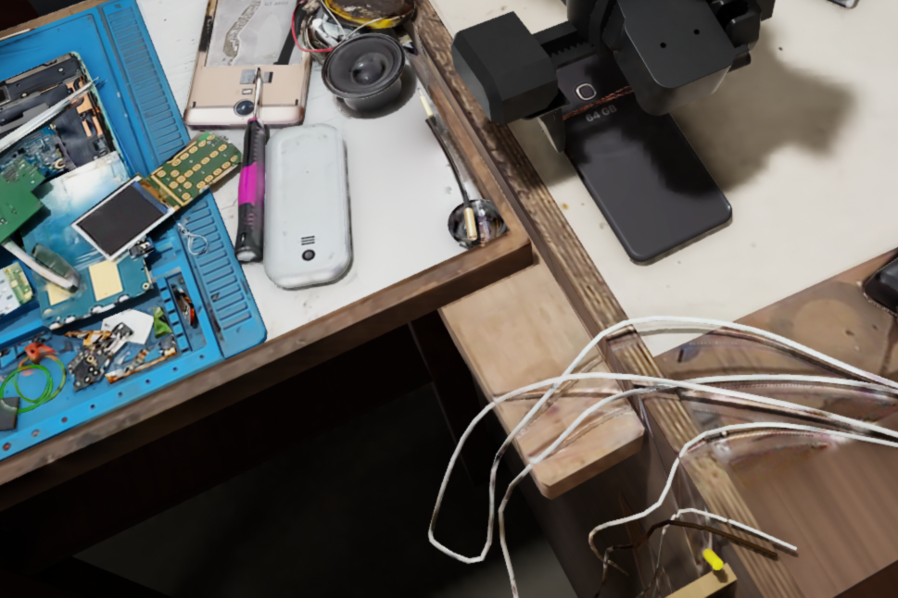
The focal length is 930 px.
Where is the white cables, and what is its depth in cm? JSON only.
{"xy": [537, 385], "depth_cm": 52.4}
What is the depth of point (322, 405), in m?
0.91
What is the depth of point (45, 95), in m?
0.63
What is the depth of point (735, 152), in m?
0.60
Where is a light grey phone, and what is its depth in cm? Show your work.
Pixel: (310, 257)
Edge pixels: (264, 207), (347, 203)
Size in the image = √((347 - 264)² + (207 - 203)²) = 83 px
Real size ≈ 5.1 cm
Depth = focal length · real size / size in the image = 930 · 5.1 / 83 = 57.1 cm
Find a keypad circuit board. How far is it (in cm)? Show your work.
Pixel: (183, 168)
Edge pixels: (90, 242), (228, 138)
Size in the image = √((228 - 90)² + (242 - 138)²) = 173 px
Real size ≈ 10.7 cm
Depth = focal length · real size / size in the image = 930 · 10.7 / 173 = 57.5 cm
